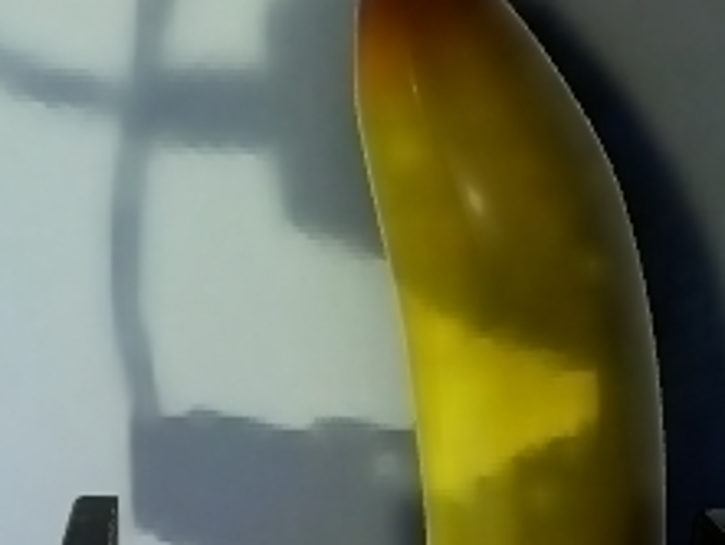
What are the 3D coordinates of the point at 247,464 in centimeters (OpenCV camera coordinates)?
(-2.4, 4.0, 20.5)

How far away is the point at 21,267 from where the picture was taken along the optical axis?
0.666 ft

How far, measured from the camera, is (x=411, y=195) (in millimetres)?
146

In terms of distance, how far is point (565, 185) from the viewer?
0.474ft

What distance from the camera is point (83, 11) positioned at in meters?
0.183

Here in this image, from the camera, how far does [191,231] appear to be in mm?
192

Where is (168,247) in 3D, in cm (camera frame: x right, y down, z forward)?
(-3.8, -0.5, 19.4)

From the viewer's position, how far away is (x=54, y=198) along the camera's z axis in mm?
196

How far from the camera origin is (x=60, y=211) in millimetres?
197

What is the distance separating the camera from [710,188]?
17.0cm

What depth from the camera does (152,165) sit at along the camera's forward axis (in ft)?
0.621

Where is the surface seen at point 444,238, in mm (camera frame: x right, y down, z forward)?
(10, -5, 145)
